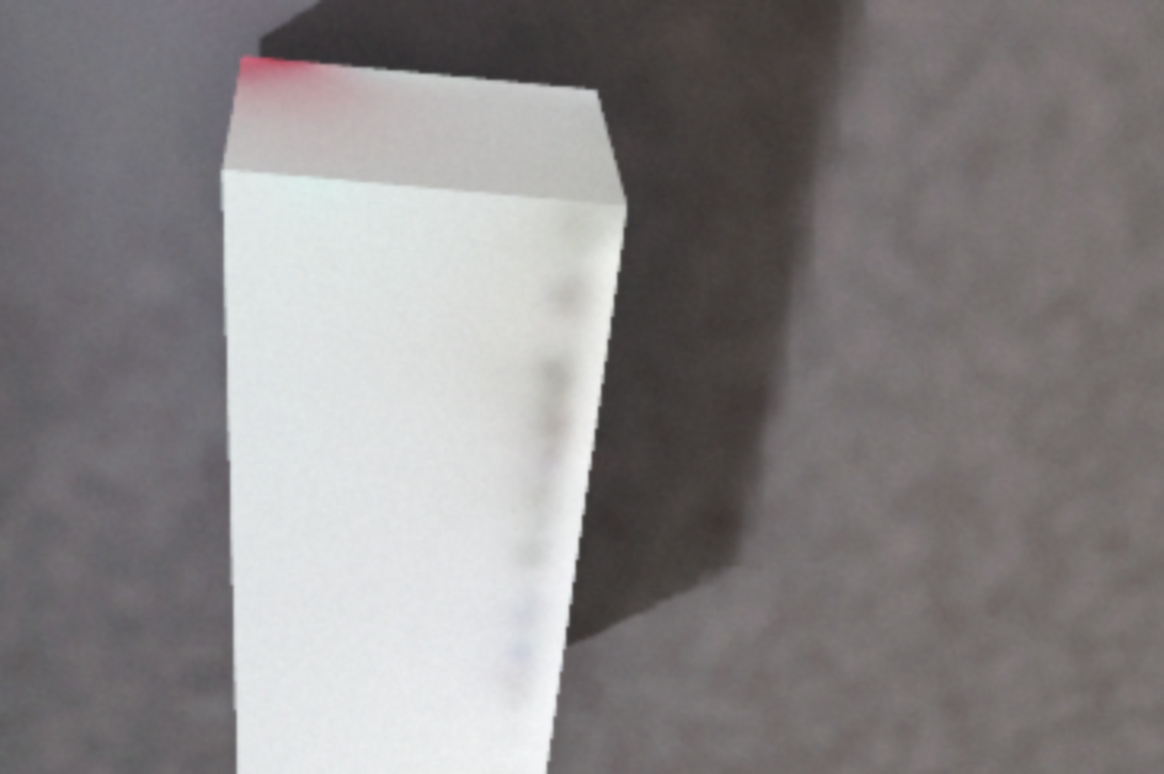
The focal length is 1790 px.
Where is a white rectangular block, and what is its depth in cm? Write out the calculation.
Location: (420, 350)
Endpoints: (230, 439), (590, 457)
Size in the image = √((590 - 230)² + (457 - 439)²) = 360 px
Real size ≈ 2.9 cm
Depth = focal length · real size / size in the image = 1790 · 2.9 / 360 = 14.4 cm
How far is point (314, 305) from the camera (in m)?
0.139
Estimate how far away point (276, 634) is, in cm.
15.6
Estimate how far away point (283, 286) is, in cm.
13.8
